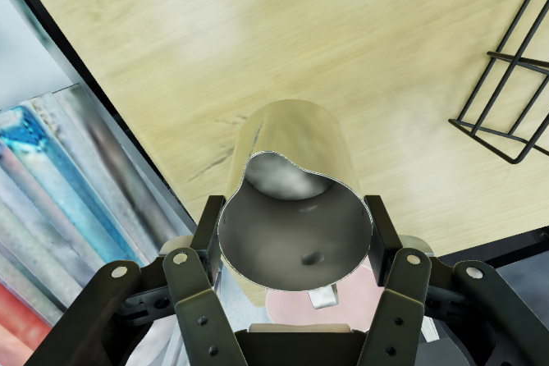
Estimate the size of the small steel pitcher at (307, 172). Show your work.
True span ≈ 10.4 cm
Opposite edges: (280, 291), (323, 107)
Apparent span = √((323 − 280)² + (291 − 107)²) = 189 px
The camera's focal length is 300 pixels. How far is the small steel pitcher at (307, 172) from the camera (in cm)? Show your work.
Depth = focal length × true span / apparent span = 300 × 10.4 / 189 = 16.5 cm
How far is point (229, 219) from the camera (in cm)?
15.7
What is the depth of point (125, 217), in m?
0.342
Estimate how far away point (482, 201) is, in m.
0.355
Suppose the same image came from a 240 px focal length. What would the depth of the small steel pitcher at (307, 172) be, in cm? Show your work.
Depth = focal length × true span / apparent span = 240 × 10.4 / 189 = 13.2 cm
